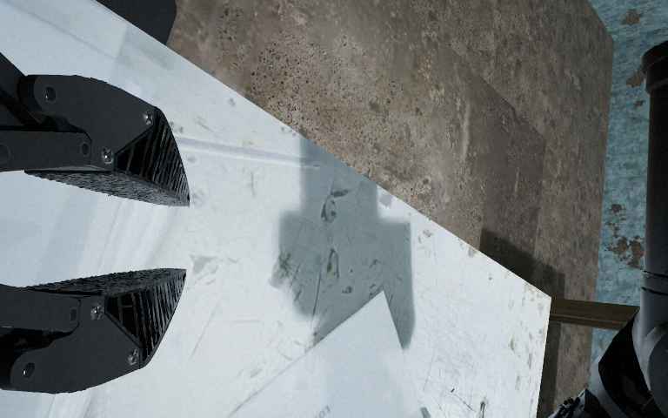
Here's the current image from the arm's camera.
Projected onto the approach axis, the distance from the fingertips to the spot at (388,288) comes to 250 millimetres.
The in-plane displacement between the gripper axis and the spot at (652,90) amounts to 256 millimetres right and 96 millimetres up.
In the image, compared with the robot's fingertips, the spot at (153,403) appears lower.
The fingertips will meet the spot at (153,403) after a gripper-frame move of 56 millimetres left, 99 millimetres down and 89 millimetres forward.
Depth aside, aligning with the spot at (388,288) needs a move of 84 millimetres right and 42 millimetres down.
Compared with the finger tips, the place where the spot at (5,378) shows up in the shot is lower.
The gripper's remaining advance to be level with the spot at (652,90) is 130 millimetres.
